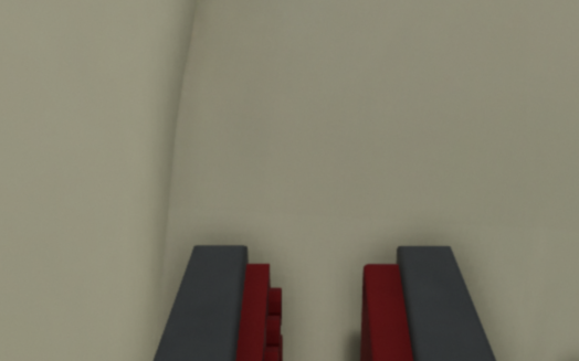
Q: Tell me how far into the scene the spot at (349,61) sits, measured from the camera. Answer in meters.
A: 0.093 m
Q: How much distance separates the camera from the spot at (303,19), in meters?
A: 0.093 m
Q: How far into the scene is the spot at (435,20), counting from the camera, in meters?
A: 0.094 m
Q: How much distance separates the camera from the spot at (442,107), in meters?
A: 0.093 m
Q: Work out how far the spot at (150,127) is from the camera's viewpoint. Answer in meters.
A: 0.098 m
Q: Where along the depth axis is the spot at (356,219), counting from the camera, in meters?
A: 0.092 m
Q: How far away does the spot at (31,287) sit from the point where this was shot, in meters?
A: 0.094 m
